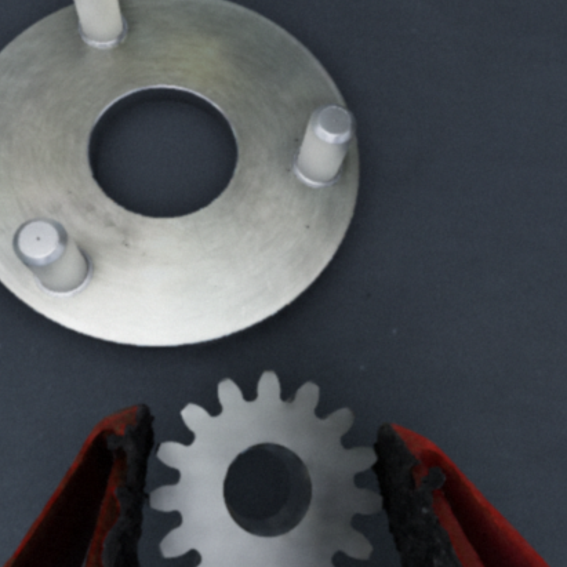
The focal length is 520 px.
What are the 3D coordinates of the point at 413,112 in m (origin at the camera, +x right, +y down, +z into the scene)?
(0.050, -0.066, 0.207)

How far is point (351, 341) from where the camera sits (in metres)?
0.17

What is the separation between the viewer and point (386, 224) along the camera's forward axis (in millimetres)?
190

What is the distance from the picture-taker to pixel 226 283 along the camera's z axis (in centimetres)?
16.6

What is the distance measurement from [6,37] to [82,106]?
0.05 metres

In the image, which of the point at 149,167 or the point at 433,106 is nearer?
the point at 149,167

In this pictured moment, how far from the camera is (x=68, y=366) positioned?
158mm

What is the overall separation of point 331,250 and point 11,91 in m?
0.12

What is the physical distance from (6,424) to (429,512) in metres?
0.13

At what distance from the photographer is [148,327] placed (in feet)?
0.52

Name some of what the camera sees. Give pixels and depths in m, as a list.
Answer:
- silver carrier plate [104,265]: 0.162 m

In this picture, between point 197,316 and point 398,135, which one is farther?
point 398,135

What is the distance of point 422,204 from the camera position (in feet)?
0.64

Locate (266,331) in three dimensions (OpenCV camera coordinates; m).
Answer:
(-0.006, 0.016, 0.171)

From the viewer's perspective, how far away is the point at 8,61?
18.0cm

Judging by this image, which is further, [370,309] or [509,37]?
[509,37]

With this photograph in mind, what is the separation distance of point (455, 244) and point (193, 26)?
12.5cm

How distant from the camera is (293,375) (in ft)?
0.55
